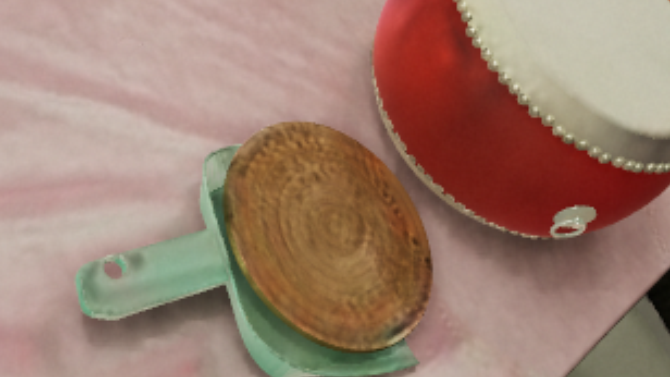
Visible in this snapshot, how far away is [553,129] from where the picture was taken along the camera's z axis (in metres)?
0.533

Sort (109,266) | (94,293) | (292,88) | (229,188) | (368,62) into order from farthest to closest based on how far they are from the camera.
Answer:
1. (368,62)
2. (292,88)
3. (229,188)
4. (109,266)
5. (94,293)

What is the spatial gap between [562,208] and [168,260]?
0.259 meters

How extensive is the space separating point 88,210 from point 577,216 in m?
0.308

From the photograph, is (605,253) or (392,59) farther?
(605,253)

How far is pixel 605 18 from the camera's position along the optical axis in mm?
594

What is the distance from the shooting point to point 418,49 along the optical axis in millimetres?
564

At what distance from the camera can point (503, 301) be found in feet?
2.001

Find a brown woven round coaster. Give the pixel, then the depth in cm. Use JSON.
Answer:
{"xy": [329, 236], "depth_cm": 54.0}

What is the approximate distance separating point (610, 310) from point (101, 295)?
1.292 feet

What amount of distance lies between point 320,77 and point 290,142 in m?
0.087

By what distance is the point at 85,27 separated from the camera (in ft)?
1.765

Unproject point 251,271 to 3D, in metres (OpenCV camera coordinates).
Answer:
(-0.047, 0.046, 0.492)

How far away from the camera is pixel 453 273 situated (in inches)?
23.57

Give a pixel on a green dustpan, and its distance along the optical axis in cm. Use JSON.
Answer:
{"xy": [135, 290], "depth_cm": 44.1}

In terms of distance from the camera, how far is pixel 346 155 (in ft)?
1.913

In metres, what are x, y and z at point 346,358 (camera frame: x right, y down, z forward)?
(0.007, 0.099, 0.518)

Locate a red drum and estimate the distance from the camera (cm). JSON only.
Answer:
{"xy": [531, 129], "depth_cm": 53.6}

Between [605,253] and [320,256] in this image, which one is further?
[605,253]

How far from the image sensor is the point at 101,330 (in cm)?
45.0
